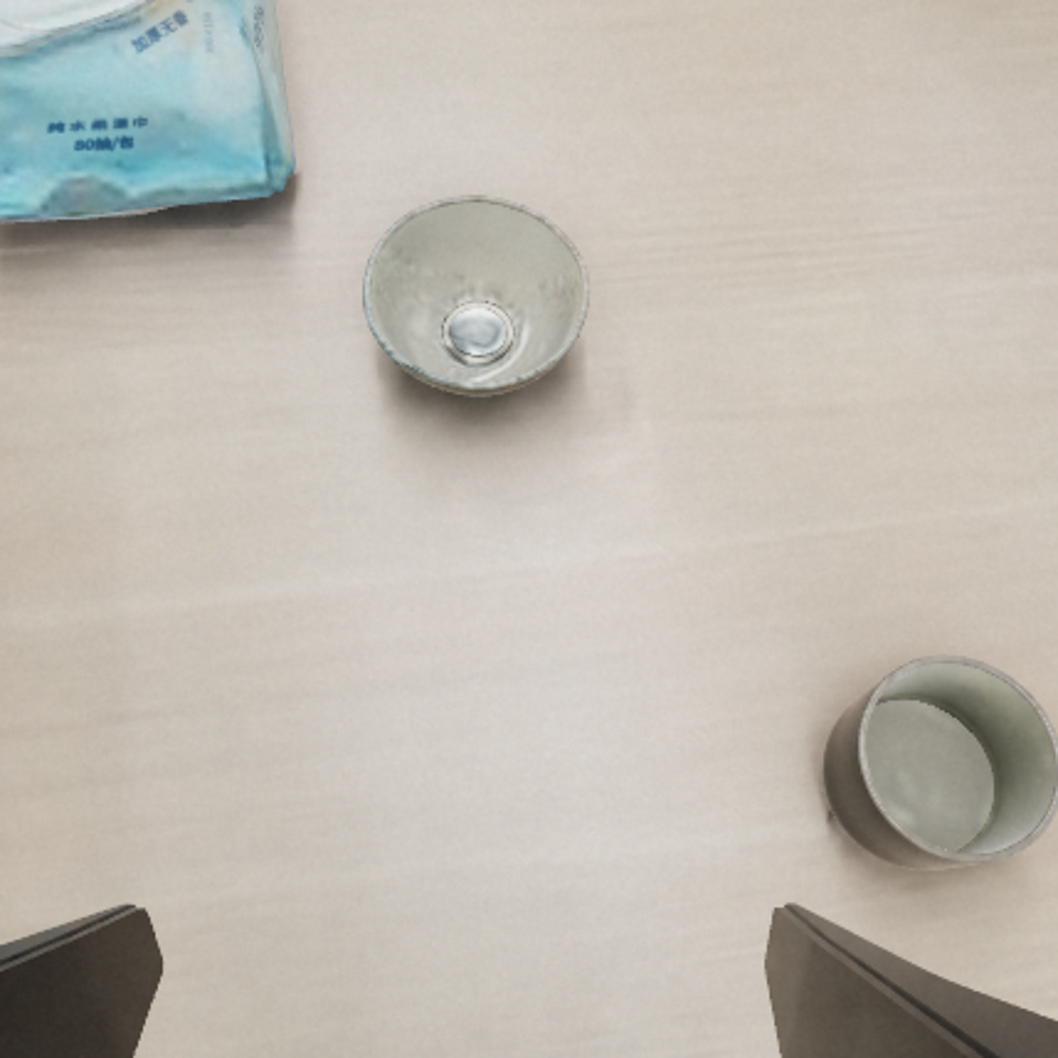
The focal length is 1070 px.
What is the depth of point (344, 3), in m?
0.43
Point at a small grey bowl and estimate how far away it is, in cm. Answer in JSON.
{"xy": [482, 324], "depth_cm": 37.0}
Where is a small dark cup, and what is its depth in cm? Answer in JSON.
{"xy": [918, 765], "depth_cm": 32.3}
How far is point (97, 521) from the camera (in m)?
0.35
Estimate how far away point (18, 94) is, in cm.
34.4
